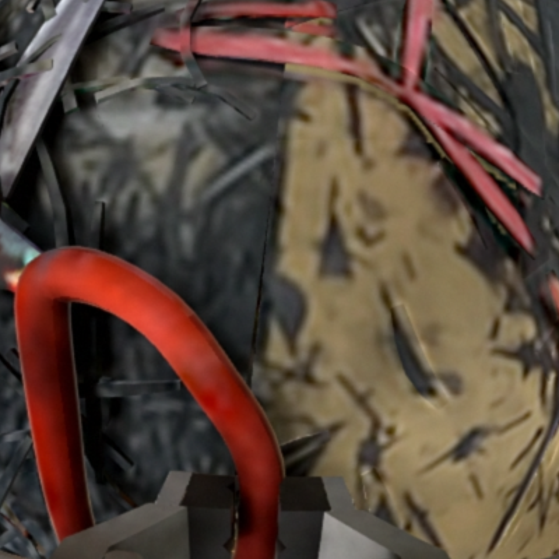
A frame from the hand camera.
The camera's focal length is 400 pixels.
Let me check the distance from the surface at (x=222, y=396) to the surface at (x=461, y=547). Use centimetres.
Around 10.5 centimetres, point to point.
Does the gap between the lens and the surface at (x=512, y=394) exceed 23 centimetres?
No.
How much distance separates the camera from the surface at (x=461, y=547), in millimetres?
106 millimetres from the camera.
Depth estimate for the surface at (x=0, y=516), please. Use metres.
I'd say 0.080 metres.
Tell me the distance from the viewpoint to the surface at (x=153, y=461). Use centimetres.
Depth: 9.9 centimetres.
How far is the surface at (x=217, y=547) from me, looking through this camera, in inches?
It's about 2.5 inches away.
